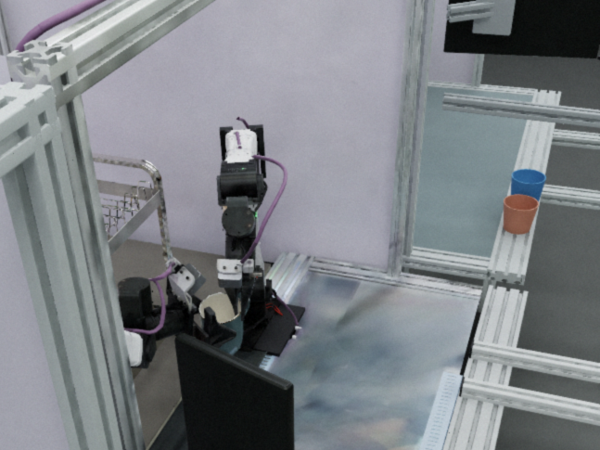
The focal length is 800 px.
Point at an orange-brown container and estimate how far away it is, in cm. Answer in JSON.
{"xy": [517, 210], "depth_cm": 203.4}
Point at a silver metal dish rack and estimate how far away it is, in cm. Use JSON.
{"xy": [157, 199], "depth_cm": 157.6}
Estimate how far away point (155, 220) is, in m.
2.18
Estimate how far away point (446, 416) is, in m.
1.56
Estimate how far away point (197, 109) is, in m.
1.93
